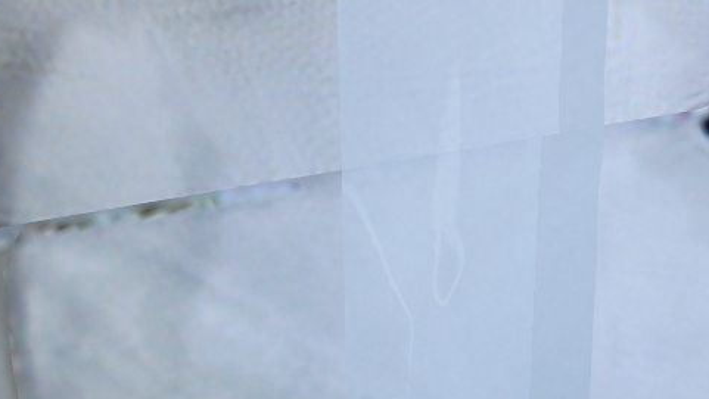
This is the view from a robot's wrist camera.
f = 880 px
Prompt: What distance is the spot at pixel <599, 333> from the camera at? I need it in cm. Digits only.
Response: 22.1

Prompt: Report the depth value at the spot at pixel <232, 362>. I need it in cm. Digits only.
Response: 22.0

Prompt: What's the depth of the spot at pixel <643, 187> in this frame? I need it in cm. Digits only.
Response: 21.3

